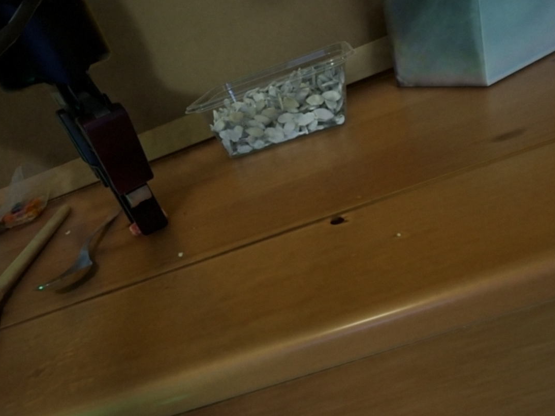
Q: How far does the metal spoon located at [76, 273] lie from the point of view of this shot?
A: 23.9 centimeters.
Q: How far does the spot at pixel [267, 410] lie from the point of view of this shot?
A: 25.4 centimeters.
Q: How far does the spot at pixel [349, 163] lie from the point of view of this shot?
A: 28.1 centimeters.
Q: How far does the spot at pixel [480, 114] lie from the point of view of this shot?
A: 27.9 centimeters.
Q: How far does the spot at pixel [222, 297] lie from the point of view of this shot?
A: 18.8 centimeters.
